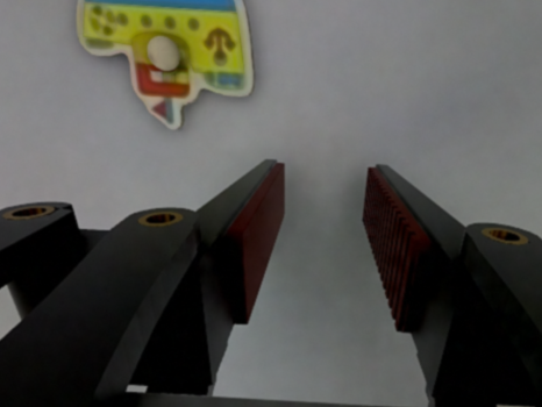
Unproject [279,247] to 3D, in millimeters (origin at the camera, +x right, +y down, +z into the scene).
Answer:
(7, 28, 188)

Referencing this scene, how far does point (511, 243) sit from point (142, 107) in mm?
175

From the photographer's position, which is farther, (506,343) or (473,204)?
(473,204)

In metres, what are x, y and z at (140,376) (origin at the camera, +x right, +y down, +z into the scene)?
(-0.021, 0.029, 0.053)

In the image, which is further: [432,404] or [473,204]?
[473,204]

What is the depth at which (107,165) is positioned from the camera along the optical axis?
0.624 feet

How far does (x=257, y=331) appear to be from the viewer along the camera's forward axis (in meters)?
0.207

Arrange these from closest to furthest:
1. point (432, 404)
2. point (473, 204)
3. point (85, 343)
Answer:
1. point (85, 343)
2. point (432, 404)
3. point (473, 204)

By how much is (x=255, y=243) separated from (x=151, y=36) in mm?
132

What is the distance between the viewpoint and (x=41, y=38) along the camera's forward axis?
0.582ft

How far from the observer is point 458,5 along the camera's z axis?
143mm

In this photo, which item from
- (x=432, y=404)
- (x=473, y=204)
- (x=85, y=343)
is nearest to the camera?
(x=85, y=343)

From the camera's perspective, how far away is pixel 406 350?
194 millimetres

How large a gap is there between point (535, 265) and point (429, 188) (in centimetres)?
14.2

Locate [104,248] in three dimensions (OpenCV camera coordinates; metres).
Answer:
(-0.019, 0.006, 0.041)

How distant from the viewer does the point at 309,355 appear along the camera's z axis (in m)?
0.207

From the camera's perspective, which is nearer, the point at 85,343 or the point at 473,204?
the point at 85,343

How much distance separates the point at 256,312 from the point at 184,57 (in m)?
0.144

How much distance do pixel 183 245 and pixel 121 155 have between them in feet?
0.531

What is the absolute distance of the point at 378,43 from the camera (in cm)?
15.2

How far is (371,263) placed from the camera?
181 mm

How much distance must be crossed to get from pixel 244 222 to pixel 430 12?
0.461 ft

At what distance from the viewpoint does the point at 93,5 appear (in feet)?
0.540
